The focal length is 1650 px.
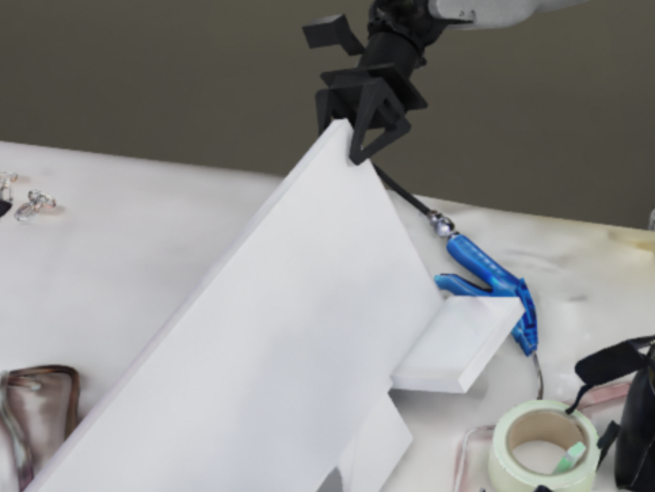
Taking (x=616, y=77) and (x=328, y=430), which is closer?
(x=328, y=430)

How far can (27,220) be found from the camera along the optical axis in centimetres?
195.4

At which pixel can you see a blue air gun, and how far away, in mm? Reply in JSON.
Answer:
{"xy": [449, 282], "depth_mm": 1894}

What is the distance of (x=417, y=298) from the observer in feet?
5.807

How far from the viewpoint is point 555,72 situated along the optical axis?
3274mm

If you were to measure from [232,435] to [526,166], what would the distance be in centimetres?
163.8

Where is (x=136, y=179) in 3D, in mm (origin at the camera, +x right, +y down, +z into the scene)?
(-228, -79, 2016)

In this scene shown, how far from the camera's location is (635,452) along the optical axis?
1.661 m

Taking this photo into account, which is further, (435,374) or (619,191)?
(619,191)

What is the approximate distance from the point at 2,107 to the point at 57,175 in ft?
3.915

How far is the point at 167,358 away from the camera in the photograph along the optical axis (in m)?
1.505

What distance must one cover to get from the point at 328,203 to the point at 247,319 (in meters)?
0.164

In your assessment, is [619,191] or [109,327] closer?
[109,327]

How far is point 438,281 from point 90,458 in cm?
58.8

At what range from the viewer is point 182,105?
3.180 m

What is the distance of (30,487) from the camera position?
4.606ft

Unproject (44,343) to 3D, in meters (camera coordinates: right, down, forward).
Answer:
(-0.310, 0.108, 1.844)

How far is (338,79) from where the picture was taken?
5.703 feet
